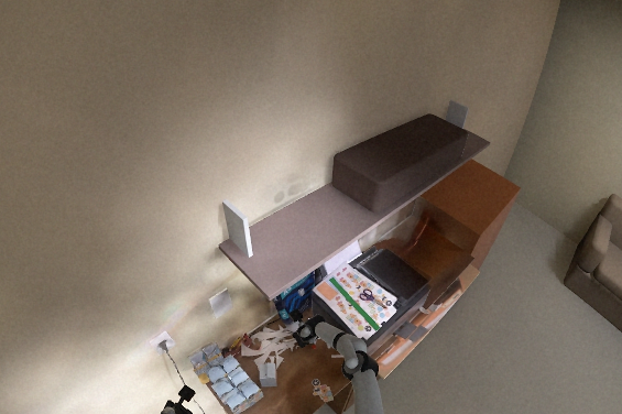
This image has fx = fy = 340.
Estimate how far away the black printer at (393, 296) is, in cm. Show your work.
True span ≈ 44.4 cm
Endpoints: (385, 248), (402, 341)
Span in the image = √((402 − 385)² + (341 − 248)²) = 95 px
Depth = focal length × true span / span in the image = 340 × 44.4 / 95 = 158.9 cm
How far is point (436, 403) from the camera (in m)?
2.113
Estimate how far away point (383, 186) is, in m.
1.067
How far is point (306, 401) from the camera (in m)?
1.281
